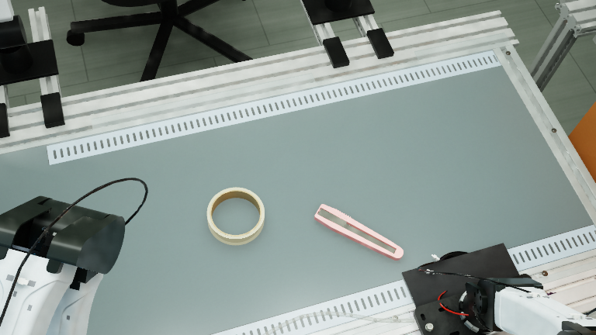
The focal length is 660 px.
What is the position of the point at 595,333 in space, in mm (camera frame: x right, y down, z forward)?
(285, 160, 635)

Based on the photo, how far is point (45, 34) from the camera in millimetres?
1224

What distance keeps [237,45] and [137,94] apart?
3.556ft

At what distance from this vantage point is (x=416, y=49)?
4.177 ft

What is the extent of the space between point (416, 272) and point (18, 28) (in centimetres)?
76.1

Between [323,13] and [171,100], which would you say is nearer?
[171,100]

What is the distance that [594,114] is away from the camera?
1.142 meters

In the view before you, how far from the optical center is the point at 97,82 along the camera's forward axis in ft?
6.887

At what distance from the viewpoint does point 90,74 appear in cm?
211.2

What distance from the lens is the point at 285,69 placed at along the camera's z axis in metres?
1.225

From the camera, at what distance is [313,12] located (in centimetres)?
129.0

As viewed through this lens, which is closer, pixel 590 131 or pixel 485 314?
pixel 485 314

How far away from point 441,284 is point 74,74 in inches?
59.30

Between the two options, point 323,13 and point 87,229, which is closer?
point 87,229

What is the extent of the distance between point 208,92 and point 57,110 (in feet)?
0.851

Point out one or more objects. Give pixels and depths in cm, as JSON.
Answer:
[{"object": "pink box cutter", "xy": [333, 215], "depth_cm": 106.4}, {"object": "clear hose", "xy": [289, 321], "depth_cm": 96.7}]

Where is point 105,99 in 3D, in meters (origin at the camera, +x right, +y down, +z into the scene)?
(-0.339, -0.119, 1.162)

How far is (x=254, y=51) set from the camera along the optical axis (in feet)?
7.248
